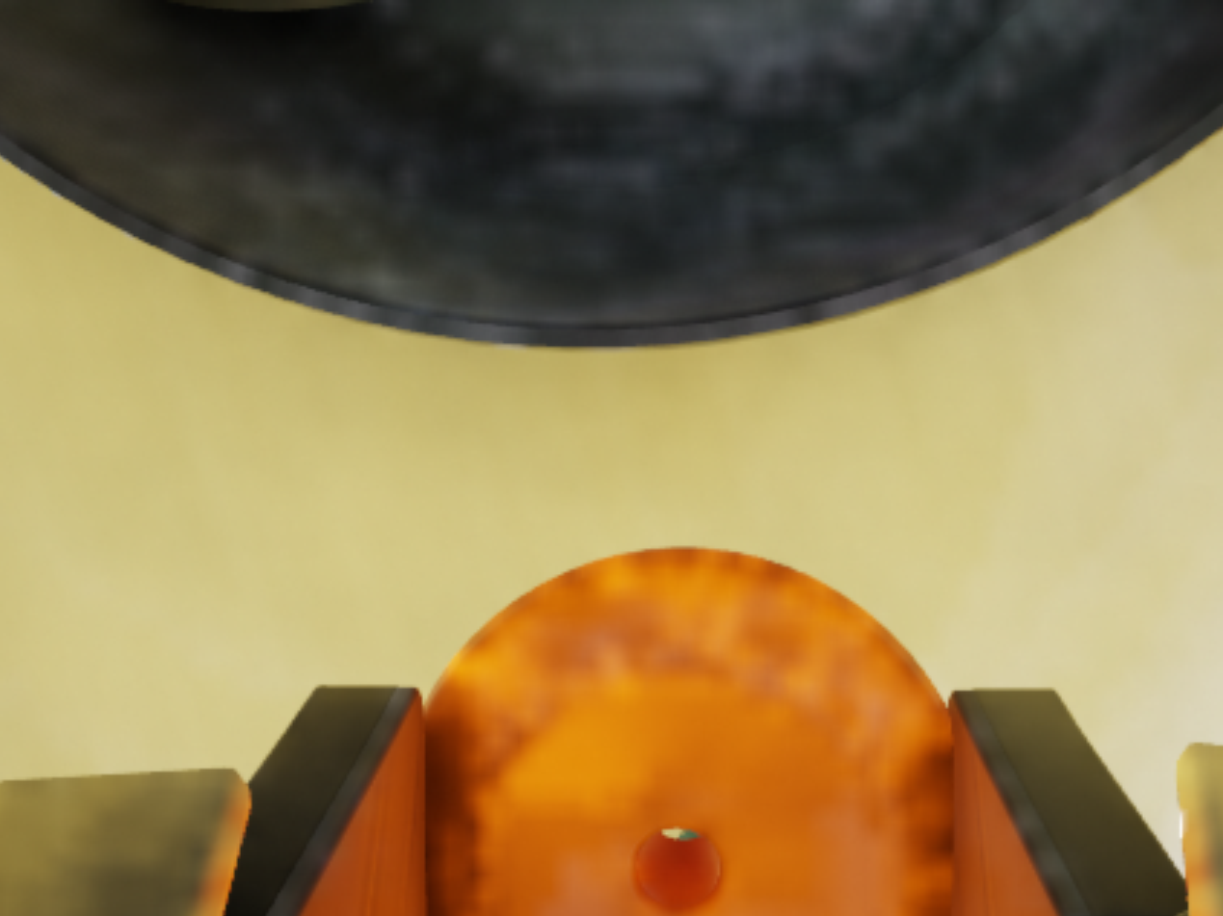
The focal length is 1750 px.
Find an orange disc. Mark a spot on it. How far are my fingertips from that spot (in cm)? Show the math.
Where the fingertips would meet: at (682, 834), depth ~ 11.6 cm
Orange disc: at (787, 914), depth ~ 11.0 cm
Forward = object depth - fingertip depth = 11.0 - 11.6 = -0.6 cm
Right of the fingertips ~ 0.7 cm
Down from the fingertips ~ 0.4 cm
Distance = sqrt(forward**2 + right**2 + down**2) = sqrt((-0.6)**2 + 0.7**2 + 0.4**2) = 1.0 cm
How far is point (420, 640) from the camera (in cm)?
22.5
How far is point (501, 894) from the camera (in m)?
0.11
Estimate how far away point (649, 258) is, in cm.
18.5
